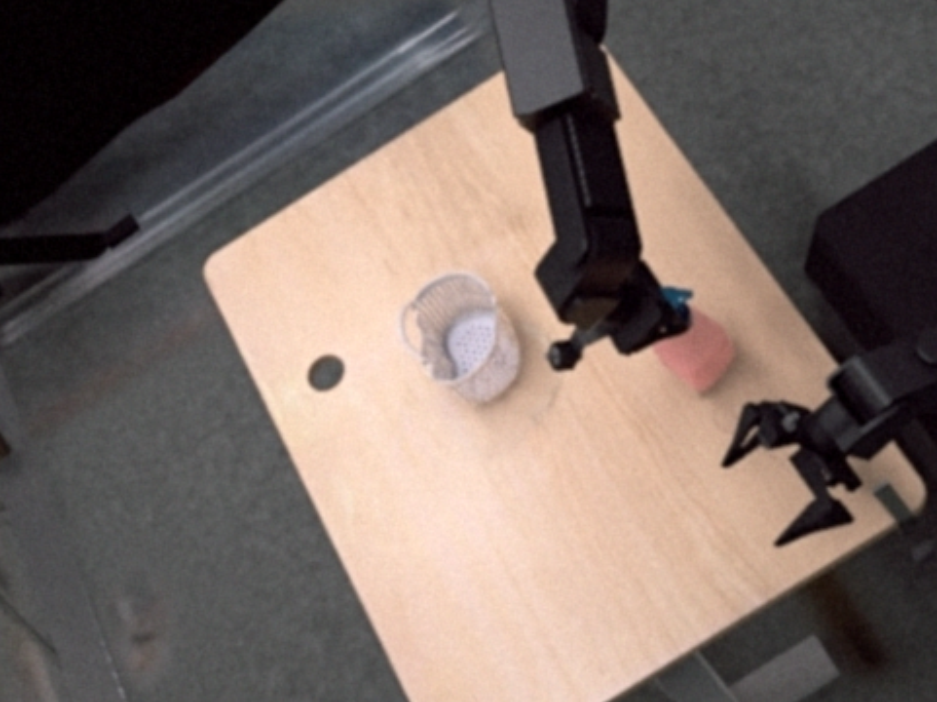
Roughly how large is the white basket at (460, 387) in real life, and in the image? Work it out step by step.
Physical size: about 15.3 cm
Opposite edges: (423, 288), (506, 387)
Size in pixels = sqrt((506 - 423)^2 + (387 - 288)^2) = 129 px
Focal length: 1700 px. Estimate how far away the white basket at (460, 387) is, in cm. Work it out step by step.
Depth = focal length * physical size / size in pixels = 1700 * 15.3 / 129 = 201.6 cm
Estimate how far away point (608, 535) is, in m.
1.90
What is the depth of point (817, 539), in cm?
182.0
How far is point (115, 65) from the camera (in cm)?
311.1
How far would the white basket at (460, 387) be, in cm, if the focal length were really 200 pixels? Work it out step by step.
Depth = focal length * physical size / size in pixels = 200 * 15.3 / 129 = 23.7 cm
